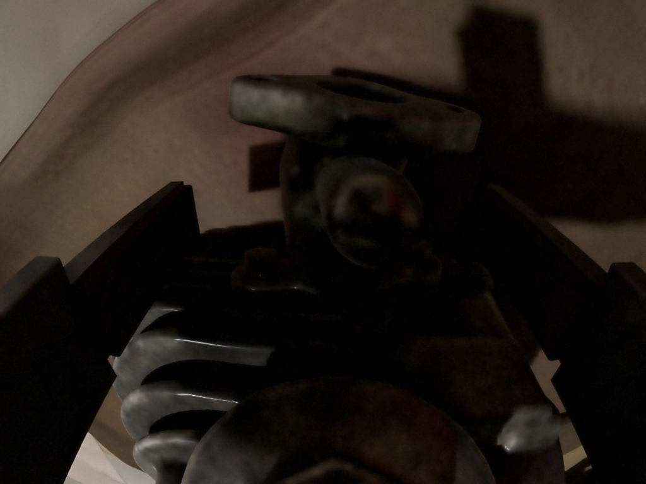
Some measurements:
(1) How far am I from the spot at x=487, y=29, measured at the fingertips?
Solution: 84 mm.
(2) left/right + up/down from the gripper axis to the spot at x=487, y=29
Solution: Move 52 mm to the right and 55 mm up.
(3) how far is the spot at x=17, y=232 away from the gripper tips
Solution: Distance is 174 mm.
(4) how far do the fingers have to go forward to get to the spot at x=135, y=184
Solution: The spot at x=135, y=184: 37 mm.
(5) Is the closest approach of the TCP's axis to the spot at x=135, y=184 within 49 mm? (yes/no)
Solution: no
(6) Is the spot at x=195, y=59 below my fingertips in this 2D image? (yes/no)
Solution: No.
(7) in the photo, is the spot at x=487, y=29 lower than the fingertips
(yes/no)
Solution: No.
